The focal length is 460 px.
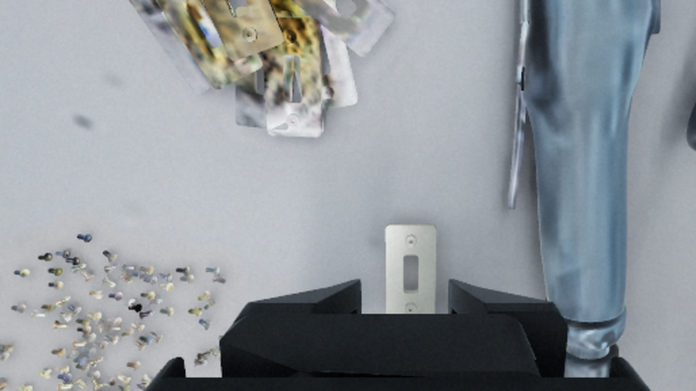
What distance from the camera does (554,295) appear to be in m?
0.182

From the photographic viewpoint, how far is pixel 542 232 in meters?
0.179

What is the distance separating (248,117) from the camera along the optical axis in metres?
0.196

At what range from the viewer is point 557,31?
0.468ft

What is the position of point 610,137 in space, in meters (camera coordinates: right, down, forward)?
(0.094, -0.021, 0.150)

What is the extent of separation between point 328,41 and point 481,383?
143 mm

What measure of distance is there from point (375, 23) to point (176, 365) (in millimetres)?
137

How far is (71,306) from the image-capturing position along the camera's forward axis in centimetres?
23.6

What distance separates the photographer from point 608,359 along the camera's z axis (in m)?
0.183

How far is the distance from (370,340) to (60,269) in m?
0.184

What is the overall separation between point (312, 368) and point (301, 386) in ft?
0.035

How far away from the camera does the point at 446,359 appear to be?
0.313ft

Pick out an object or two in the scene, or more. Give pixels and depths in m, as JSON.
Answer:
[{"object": "light blue electric screwdriver", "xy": [578, 112], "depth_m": 0.148}, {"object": "off-white clasp plate", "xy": [396, 248], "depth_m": 0.205}]

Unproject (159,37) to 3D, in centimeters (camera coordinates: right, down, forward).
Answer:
(-7.2, -6.3, 19.1)

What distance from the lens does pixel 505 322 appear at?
104mm
